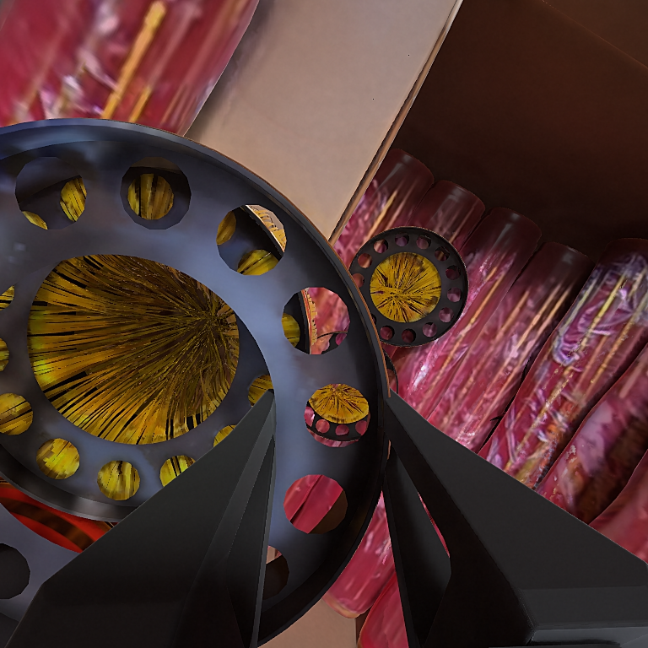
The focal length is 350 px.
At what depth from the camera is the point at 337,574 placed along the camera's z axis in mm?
103

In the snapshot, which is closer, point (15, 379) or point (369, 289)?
point (15, 379)

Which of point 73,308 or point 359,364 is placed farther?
point 73,308

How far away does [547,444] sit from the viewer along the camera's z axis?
0.423m

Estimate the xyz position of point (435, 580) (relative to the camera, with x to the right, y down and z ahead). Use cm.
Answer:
(2.7, 6.1, 8.3)

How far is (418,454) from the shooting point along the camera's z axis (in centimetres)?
7.0

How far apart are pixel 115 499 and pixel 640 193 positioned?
0.580 meters

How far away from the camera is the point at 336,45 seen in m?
0.277

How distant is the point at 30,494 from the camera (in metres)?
0.158

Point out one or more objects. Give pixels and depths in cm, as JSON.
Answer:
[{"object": "black holed ring", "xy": [94, 233], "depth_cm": 10.1}]

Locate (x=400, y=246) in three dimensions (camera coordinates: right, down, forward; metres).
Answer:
(0.107, -0.108, 0.486)

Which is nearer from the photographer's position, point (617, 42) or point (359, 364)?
point (359, 364)

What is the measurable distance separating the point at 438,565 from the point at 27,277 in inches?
7.74

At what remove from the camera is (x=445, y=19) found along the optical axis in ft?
0.908

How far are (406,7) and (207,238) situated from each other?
0.302 metres

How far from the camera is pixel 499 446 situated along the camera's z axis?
45.0cm

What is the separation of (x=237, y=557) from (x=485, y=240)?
1.632 ft

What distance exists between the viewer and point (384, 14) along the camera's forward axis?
0.276 m
